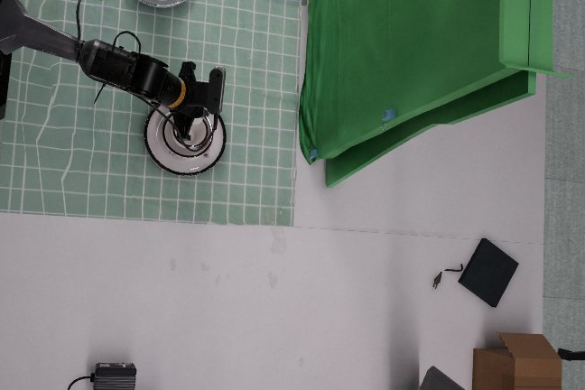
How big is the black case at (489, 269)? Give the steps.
Real span ≈ 14.1 cm
Opposite edges: (476, 295), (501, 250)
Apparent span = √((501 - 476)² + (295 - 250)²) = 51 px
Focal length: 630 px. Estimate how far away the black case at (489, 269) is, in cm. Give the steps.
Depth = focal length · real span / apparent span = 630 · 14.1 / 51 = 174.2 cm
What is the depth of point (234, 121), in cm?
149.9
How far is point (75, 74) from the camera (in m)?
1.39
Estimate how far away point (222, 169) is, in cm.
147.9
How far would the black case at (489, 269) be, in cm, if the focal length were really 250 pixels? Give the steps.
Depth = focal length · real span / apparent span = 250 · 14.1 / 51 = 69.1 cm
